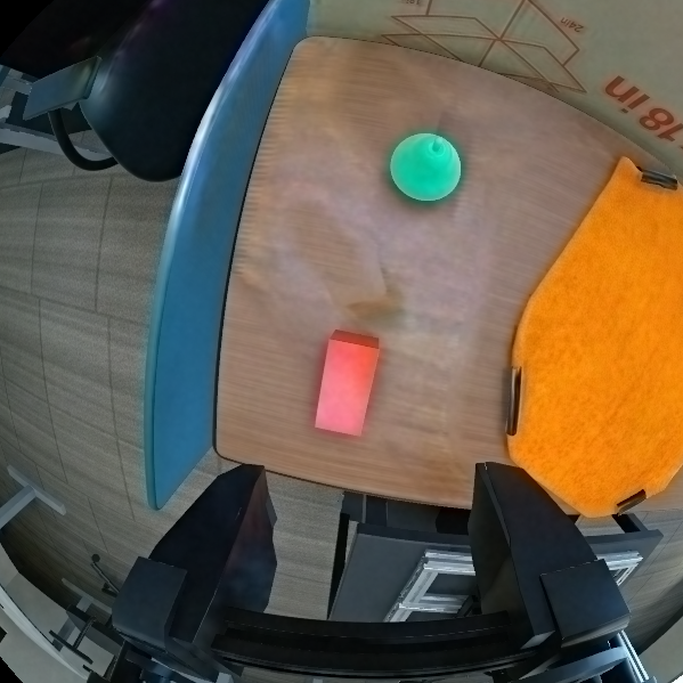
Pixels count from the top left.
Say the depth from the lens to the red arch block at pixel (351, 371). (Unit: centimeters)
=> 19.2 centimeters
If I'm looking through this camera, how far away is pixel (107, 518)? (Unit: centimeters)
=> 128.4 centimeters
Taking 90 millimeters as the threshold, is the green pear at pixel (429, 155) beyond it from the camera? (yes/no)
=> Yes
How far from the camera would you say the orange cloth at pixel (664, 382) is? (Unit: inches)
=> 7.6 inches
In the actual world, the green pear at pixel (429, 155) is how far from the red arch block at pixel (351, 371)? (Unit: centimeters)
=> 12.5 centimeters
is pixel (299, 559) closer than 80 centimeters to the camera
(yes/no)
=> No
